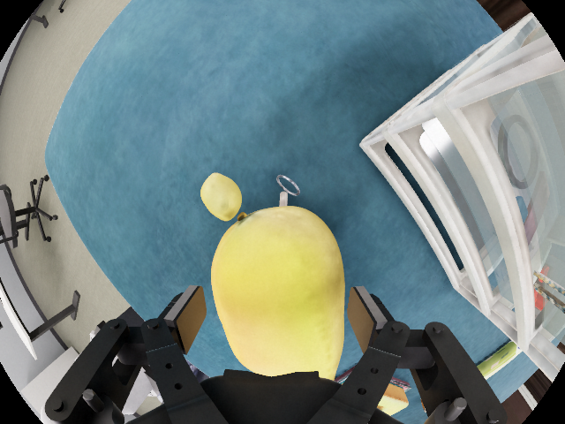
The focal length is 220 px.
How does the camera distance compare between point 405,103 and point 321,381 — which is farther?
point 405,103

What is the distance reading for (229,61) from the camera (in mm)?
181

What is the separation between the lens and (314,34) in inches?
6.54

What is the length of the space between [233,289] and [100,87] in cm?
32.6

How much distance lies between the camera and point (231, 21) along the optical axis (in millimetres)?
170

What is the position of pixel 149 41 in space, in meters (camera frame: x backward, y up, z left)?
(-0.181, 0.212, 0.166)

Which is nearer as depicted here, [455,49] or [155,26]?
[455,49]

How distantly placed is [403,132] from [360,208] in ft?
0.302

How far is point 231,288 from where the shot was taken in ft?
0.391

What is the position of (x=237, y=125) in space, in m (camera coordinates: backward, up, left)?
(-0.193, 0.081, 0.043)

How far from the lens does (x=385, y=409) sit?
19.8cm

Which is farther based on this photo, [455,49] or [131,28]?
[131,28]

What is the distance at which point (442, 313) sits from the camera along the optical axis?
20.8cm

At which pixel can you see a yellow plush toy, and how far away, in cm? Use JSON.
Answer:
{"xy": [264, 315], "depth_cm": 12.1}

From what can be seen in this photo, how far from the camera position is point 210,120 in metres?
0.195

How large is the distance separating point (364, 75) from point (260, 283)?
197 millimetres

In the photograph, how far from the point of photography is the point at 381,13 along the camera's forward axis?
0.151 metres

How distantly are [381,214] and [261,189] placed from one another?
0.116m
